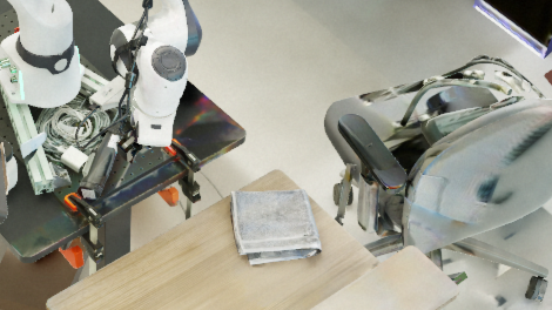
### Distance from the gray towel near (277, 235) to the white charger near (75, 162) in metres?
0.5 meters

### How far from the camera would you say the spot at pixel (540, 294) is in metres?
3.7 meters

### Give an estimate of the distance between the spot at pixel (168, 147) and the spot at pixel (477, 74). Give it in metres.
0.8 meters

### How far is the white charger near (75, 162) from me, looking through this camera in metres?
2.8 meters

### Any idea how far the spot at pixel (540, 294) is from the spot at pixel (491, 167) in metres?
0.7 meters

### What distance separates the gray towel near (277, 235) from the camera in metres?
2.8 meters

